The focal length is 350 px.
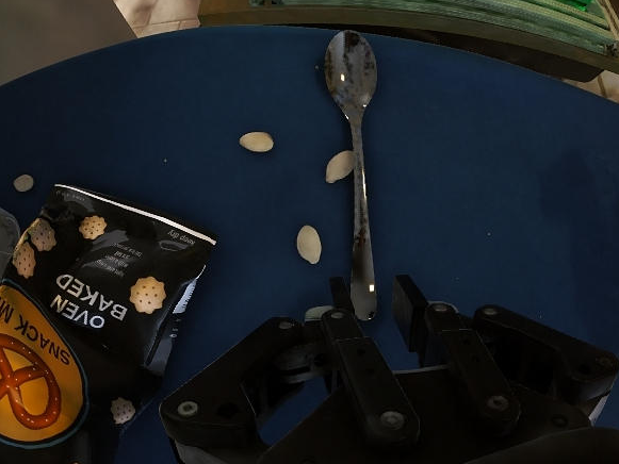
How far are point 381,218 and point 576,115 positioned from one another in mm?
195

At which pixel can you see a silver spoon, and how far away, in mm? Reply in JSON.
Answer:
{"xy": [343, 65], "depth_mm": 205}

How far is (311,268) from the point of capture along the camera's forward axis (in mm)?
186

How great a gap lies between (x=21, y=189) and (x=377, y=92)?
9.89 inches

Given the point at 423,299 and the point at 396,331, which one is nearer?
the point at 423,299

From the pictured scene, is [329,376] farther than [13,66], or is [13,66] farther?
[13,66]

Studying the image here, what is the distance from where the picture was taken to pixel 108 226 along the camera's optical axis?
0.175 metres

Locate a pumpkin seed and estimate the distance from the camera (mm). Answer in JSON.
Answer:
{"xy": [337, 163], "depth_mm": 193}

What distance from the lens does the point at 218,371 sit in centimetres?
8.9

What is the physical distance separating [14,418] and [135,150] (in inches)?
6.46

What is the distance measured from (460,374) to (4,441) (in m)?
0.162

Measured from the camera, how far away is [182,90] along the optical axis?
20.5cm

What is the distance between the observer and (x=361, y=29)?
36.8cm

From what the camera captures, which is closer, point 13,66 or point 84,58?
point 84,58

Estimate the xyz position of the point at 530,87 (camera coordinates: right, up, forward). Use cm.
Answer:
(16.9, 10.8, 21.6)

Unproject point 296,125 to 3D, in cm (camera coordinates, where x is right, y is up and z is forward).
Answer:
(-0.7, 6.3, 20.2)

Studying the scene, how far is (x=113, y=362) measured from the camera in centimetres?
15.1

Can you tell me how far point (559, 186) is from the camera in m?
0.200

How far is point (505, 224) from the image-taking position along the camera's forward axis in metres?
0.193
